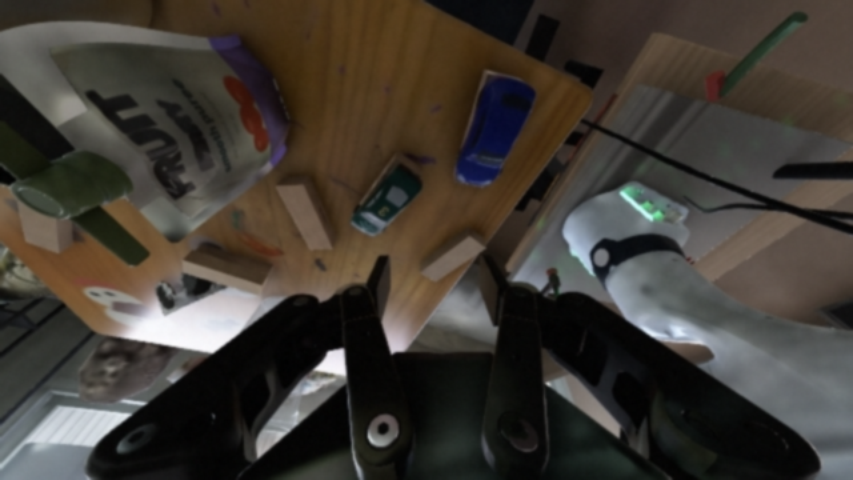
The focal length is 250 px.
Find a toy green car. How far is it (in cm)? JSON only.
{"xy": [396, 186], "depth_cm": 18.3}
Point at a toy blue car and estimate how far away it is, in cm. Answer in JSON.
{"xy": [489, 143], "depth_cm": 15.5}
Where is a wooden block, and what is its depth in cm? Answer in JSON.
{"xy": [220, 254], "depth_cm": 27.6}
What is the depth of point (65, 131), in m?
0.08
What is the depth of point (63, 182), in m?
0.08
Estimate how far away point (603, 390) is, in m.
0.08
